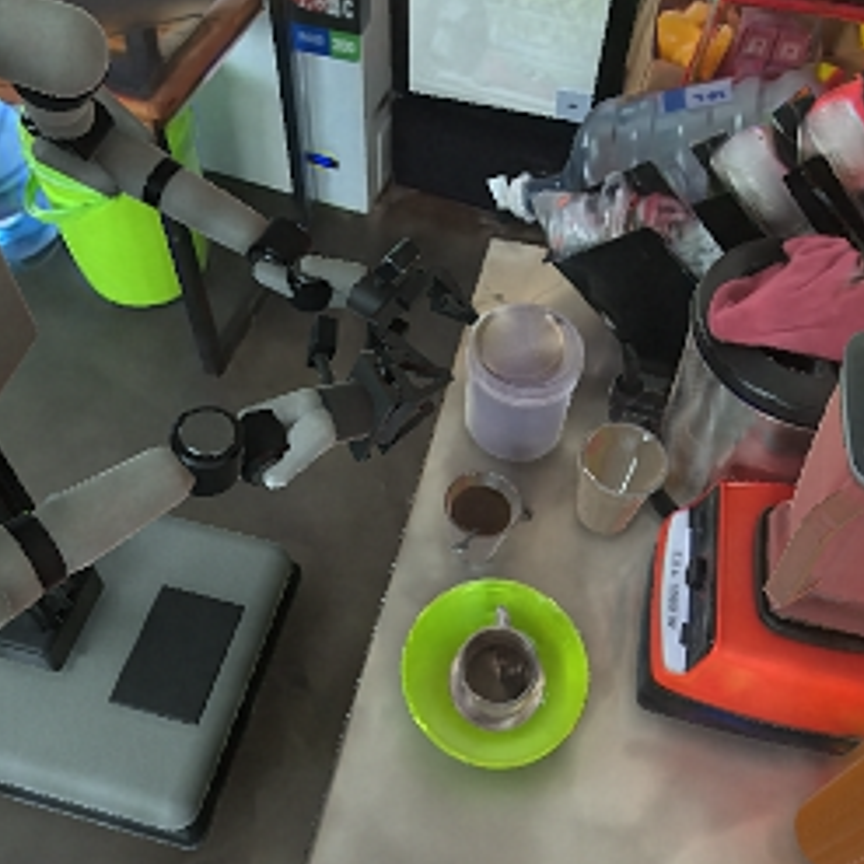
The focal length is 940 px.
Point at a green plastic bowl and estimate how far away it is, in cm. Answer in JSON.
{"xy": [435, 620], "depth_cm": 93.6}
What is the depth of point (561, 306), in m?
1.260
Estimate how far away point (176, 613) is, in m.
1.566
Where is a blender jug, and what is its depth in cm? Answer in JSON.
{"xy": [827, 529], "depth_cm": 64.1}
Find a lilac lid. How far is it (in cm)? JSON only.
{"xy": [529, 365], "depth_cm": 101.5}
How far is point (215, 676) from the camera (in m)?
1.505
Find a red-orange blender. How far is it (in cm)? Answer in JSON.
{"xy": [813, 694], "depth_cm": 81.9}
